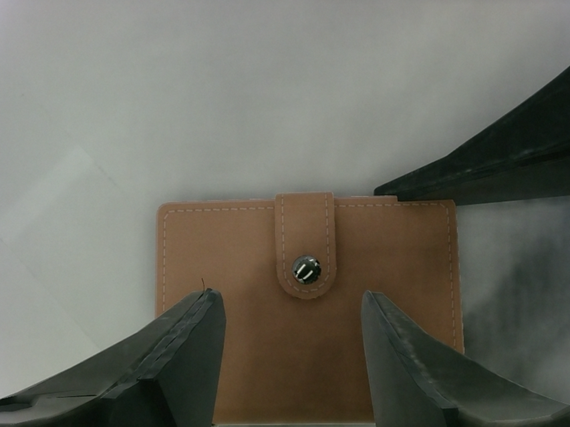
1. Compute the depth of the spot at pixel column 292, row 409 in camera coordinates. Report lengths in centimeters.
About 17.9 cm
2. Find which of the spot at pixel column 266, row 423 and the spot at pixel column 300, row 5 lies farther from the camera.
The spot at pixel column 300, row 5
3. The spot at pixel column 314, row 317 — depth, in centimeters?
About 18.2 cm
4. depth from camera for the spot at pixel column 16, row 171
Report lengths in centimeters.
About 22.1 cm
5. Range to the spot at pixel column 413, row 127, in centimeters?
About 21.3 cm
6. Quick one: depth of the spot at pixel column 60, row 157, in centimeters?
About 22.0 cm
